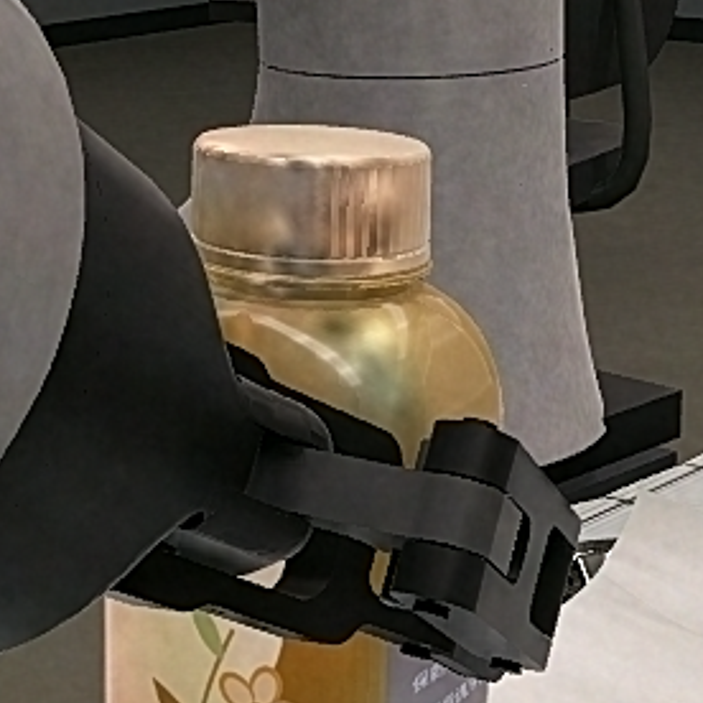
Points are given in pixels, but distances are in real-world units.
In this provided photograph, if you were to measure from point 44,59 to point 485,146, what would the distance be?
51.5cm

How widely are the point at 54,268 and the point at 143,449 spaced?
40 mm

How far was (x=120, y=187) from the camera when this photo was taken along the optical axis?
263mm

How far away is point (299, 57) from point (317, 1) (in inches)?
0.85

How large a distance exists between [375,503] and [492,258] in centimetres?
47.4

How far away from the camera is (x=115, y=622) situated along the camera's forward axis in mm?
371

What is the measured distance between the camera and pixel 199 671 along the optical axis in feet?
1.188

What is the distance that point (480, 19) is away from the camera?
2.400 feet

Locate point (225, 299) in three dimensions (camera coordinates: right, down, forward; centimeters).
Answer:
(-2.1, -0.9, 35.8)

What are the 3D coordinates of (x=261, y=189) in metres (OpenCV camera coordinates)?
(-0.015, -0.026, 0.351)

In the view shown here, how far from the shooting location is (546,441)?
2.520 feet

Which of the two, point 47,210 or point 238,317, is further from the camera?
point 238,317

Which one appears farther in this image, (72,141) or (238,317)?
(238,317)

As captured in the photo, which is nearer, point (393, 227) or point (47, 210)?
point (47, 210)

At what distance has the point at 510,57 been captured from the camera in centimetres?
74.1

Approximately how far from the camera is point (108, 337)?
249 mm

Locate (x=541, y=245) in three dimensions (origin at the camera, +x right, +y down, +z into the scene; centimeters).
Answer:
(6.8, -3.8, 76.6)

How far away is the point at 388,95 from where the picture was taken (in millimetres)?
735

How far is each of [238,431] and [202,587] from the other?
3.6 centimetres

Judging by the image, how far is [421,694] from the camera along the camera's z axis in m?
0.364
